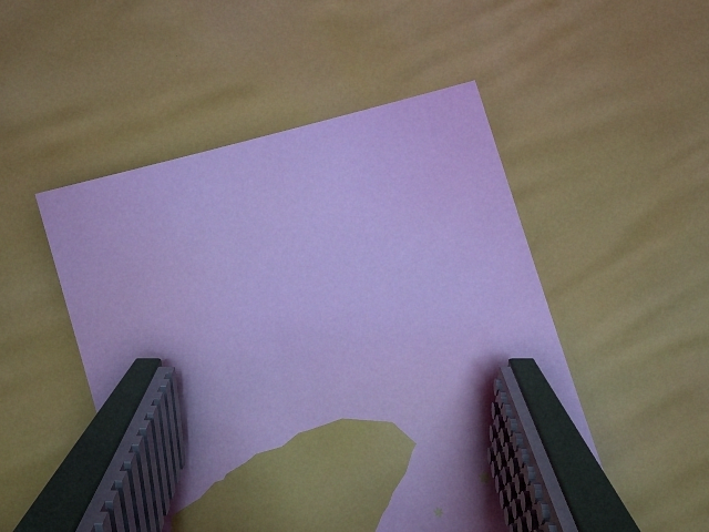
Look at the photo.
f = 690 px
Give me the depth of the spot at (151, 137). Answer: roughly 149 millimeters
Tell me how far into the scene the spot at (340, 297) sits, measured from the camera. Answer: roughly 143 millimeters
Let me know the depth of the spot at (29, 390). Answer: roughly 142 millimeters
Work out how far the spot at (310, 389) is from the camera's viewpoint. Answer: roughly 142 millimeters
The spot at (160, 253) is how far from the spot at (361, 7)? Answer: roughly 70 millimeters
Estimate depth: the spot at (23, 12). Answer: roughly 152 millimeters
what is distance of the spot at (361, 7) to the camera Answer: roughly 152 millimeters
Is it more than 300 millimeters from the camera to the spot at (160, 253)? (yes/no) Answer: no
